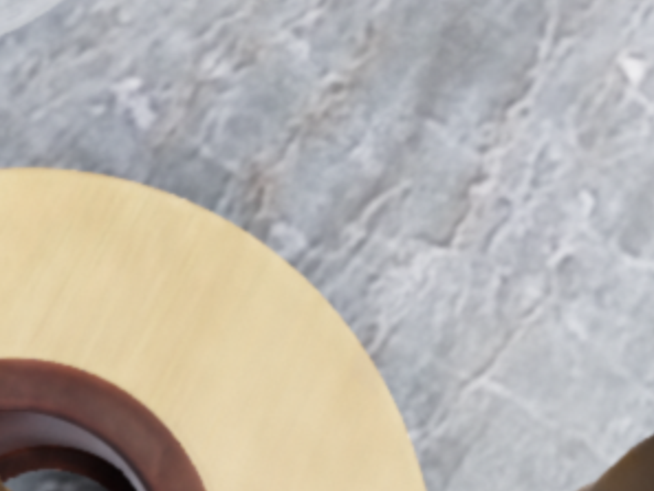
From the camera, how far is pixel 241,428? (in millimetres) 132 millimetres
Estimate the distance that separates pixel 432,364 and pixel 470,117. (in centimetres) 4.7 centimetres
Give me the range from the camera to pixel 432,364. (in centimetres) 16.6 centimetres
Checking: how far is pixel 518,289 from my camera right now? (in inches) 6.7 inches
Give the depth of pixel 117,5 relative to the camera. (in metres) 0.181 metres
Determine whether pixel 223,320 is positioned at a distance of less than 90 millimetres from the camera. no
